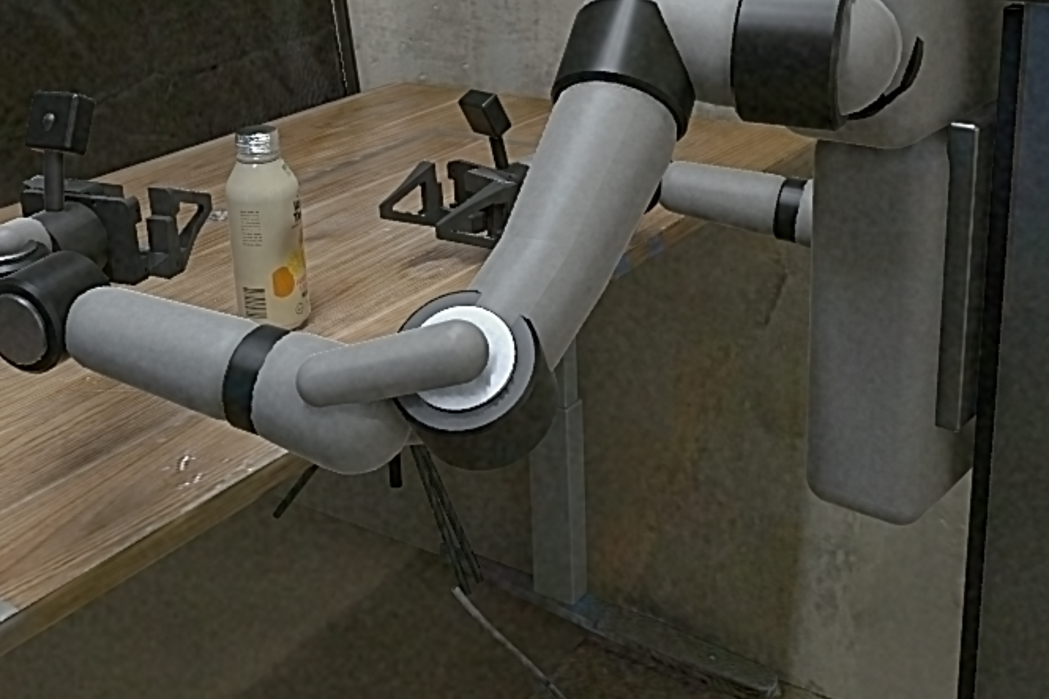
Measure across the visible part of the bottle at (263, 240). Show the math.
Physical size: about 6.5 cm
Opposite edges: (230, 244), (302, 237)
Size in the image = sqrt((302 - 230)^2 + (244 - 237)^2) = 72 px
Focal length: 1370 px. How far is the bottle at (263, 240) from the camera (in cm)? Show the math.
Depth = focal length * physical size / size in the image = 1370 * 6.5 / 72 = 123.7 cm
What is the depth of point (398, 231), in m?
1.507
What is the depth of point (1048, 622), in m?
0.945
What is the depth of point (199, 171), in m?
1.769
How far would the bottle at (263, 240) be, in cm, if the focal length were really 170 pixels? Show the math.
Depth = focal length * physical size / size in the image = 170 * 6.5 / 72 = 15.3 cm
